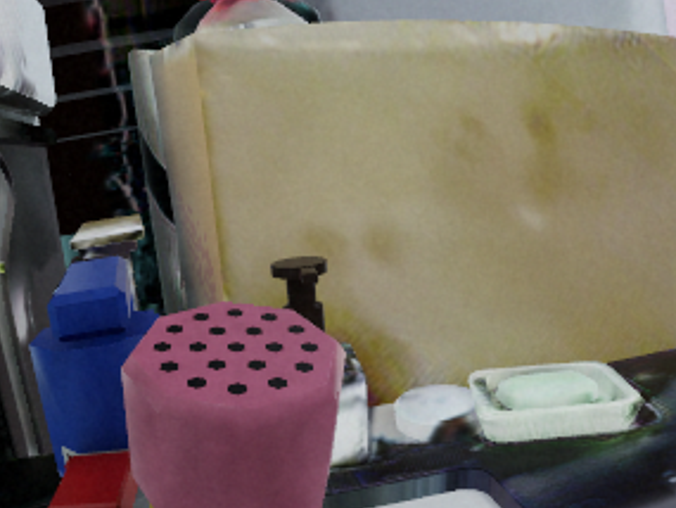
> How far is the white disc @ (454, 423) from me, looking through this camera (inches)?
Approximately 16.1 in.
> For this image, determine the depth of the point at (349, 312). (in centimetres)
Approximately 47.2 cm.
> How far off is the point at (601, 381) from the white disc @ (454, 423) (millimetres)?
Approximately 139 mm.
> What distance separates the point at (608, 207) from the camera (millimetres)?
Approximately 498 mm.
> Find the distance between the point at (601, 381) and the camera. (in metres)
Approximately 0.460 m.
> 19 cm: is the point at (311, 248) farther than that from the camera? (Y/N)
Y.
